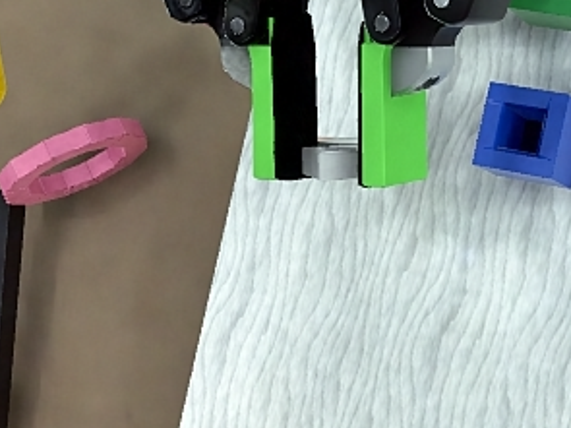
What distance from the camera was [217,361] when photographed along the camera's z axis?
0.544 metres

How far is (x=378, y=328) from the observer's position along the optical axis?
1.695 ft

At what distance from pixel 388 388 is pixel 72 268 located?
0.604 ft

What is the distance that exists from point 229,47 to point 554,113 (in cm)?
11.1

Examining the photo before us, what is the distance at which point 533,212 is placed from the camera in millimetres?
496

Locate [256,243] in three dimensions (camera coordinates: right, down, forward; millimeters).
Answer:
(-10, 11, 543)

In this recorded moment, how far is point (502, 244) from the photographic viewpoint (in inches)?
19.67

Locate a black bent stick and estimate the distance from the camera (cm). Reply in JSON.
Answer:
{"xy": [2, 283], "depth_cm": 61.8}

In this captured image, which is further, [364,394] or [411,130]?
[364,394]

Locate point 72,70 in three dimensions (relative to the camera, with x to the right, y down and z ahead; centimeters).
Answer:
(-9.1, -6.2, 65.5)

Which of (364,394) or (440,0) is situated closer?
(440,0)

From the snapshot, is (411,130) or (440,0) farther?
(411,130)

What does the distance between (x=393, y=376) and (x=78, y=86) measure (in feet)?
0.718

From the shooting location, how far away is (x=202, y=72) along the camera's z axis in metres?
0.625

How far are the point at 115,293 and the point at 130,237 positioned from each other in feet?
0.080

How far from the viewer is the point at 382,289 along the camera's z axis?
0.518 metres

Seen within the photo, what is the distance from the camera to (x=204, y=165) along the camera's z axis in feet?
2.031

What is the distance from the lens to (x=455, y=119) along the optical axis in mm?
513
